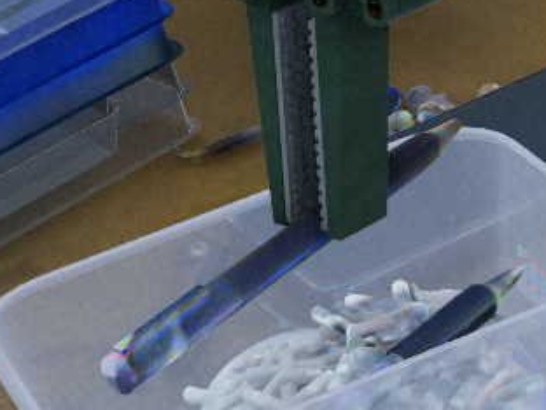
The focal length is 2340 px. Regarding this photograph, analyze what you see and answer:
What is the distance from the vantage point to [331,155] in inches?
27.11

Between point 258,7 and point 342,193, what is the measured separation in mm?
60

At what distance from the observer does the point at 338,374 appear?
0.72 meters

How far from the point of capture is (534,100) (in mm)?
890

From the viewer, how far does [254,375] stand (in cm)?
73.6

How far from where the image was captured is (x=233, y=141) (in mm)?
921

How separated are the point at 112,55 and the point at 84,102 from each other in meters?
0.02

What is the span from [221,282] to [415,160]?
89 mm

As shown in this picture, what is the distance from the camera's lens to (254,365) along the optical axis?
754 mm

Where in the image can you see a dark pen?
(170, 335)

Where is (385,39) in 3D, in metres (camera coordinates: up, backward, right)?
(0.049, -0.689, 0.033)

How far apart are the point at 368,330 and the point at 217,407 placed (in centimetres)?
5.3

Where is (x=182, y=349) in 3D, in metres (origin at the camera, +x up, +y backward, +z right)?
(-0.041, -0.664, -0.026)

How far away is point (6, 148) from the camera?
0.88 meters

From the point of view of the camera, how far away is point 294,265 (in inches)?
27.43
